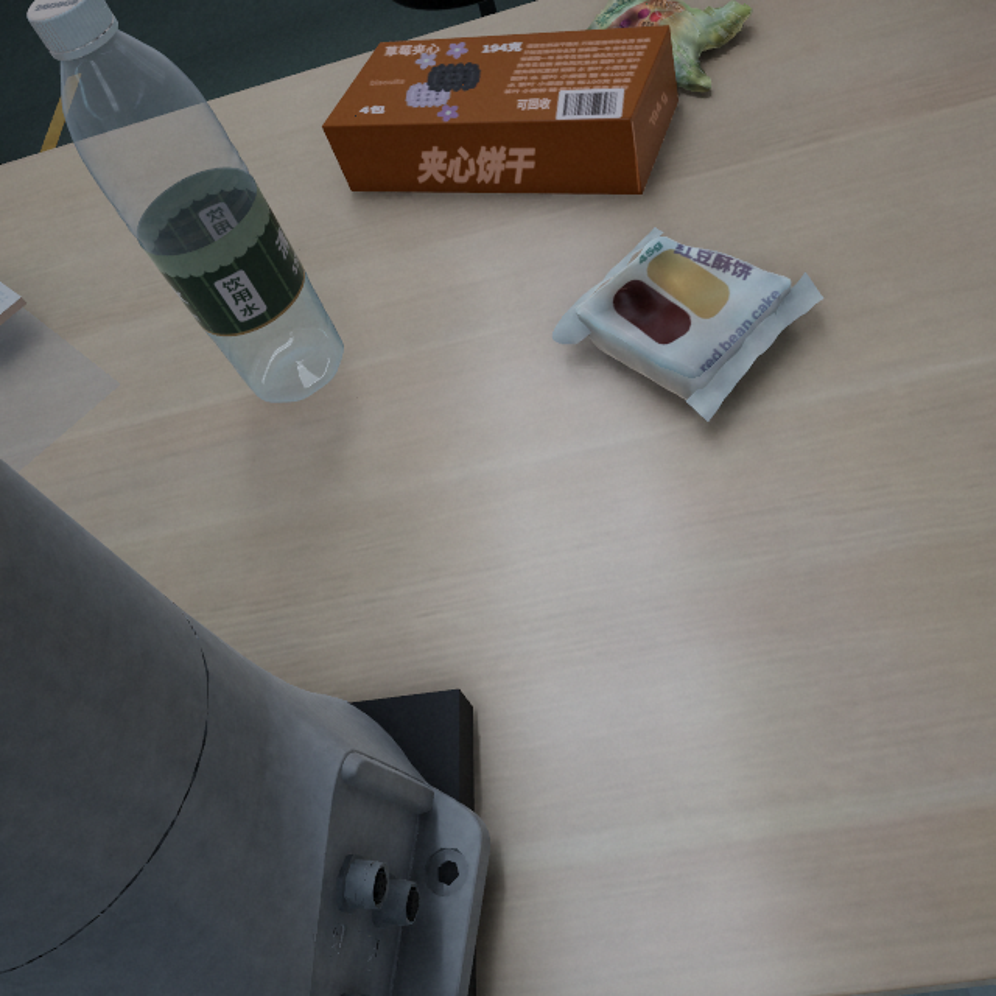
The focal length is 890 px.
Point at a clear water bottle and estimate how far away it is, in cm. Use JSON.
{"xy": [159, 134], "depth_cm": 38.1}
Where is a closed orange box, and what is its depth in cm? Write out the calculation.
Position in the image: (567, 129)
Edges: (322, 129), (675, 108)
Apparent size = √((675 - 322)² + (129 - 108)²) = 354 px
Actual size ≈ 22.8 cm
Distance from the camera = focal length × actual size / apparent size = 890 × 22.8 / 354 = 57.3 cm
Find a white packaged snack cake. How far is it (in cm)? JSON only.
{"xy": [707, 322], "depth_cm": 43.3}
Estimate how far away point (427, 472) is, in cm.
46.7
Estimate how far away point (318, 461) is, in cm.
49.1
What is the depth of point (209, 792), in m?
0.23
